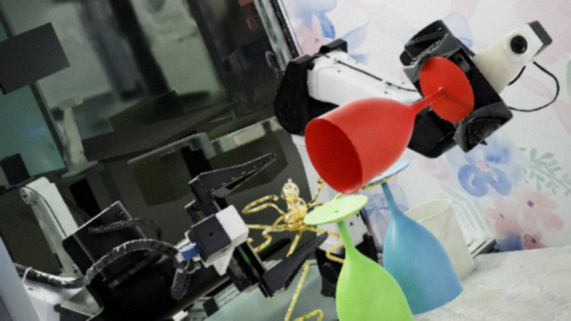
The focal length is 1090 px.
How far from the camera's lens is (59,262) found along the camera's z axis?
2.23m

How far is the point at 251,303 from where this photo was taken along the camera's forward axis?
2.06m

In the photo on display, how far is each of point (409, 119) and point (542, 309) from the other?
0.54m

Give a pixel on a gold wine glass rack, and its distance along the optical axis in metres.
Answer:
(290,193), 1.280 metres

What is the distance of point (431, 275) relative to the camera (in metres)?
1.25

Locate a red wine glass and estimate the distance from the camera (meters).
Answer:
(348, 143), 1.121 meters

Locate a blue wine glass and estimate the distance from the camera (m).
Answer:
[409,256], 1.257 m

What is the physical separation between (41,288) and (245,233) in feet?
0.88

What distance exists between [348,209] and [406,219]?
11.9 cm

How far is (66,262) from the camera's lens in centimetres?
223.3

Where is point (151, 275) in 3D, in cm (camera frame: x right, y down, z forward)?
(-13.3, 11.4, 107.3)

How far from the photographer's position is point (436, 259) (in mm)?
1260

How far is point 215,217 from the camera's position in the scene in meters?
0.99

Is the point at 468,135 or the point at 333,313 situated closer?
the point at 468,135

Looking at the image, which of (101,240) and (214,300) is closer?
(101,240)

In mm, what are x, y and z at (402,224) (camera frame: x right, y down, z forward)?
(137, 75, 1272)

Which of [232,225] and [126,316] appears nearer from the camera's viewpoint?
[232,225]

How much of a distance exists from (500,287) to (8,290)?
4.255ft

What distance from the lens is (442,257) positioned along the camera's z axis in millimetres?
1267

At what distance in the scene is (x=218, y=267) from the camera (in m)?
1.05
